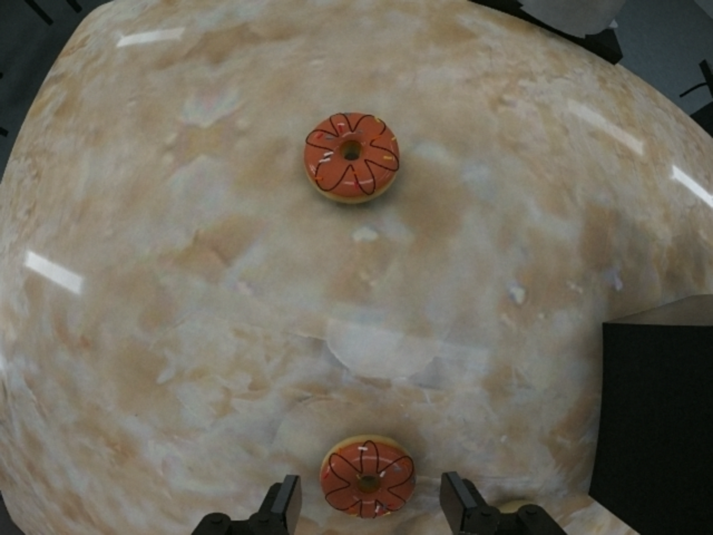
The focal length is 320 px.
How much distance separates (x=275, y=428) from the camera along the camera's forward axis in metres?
0.169

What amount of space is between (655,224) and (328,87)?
29.0cm

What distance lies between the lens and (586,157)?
189 millimetres

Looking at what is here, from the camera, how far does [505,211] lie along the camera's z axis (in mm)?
183

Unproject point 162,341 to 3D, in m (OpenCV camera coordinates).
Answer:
(-0.126, 0.048, 0.174)

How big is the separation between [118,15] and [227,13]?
18.3 cm

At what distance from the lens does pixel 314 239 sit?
0.595ft

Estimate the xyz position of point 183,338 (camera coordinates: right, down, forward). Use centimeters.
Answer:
(-10.9, 4.4, 17.5)

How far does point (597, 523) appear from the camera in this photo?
15.4 cm

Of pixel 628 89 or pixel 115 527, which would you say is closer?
pixel 115 527

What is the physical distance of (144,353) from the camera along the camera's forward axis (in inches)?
6.82

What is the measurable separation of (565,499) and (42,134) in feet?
1.943

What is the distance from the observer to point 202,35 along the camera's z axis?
7.97 inches

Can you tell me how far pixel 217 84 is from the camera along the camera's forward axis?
0.195 metres

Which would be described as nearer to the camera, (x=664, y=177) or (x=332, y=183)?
(x=332, y=183)

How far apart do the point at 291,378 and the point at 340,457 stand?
0.053m
